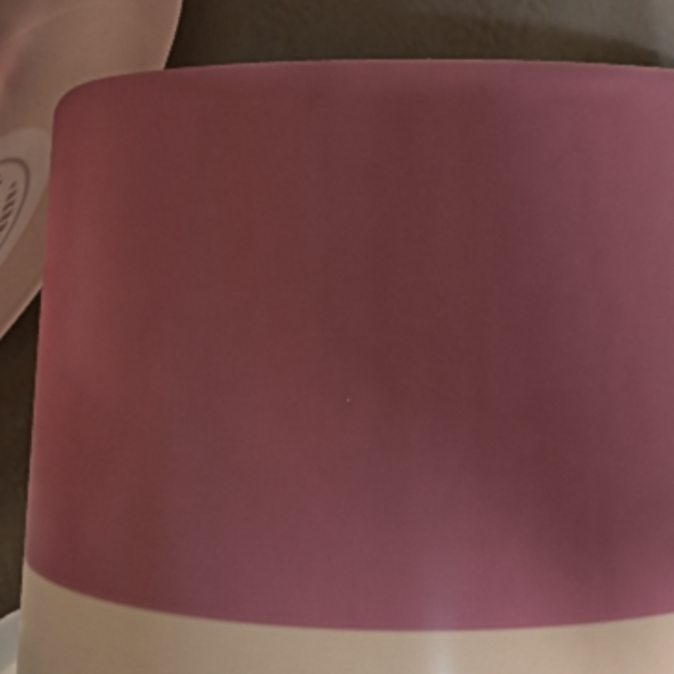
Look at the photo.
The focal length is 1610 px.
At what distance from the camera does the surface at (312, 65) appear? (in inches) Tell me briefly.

Estimated at 4.5 inches.

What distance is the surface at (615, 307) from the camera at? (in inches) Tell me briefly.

Roughly 4.5 inches from the viewpoint.

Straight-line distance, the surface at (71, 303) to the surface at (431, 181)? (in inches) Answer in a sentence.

The distance is about 1.3 inches.

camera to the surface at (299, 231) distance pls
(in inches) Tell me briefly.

Depth: 4.4 inches.

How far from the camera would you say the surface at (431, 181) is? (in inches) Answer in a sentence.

It's 4.4 inches away.

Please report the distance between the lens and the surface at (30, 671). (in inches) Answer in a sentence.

It's about 5.1 inches away.

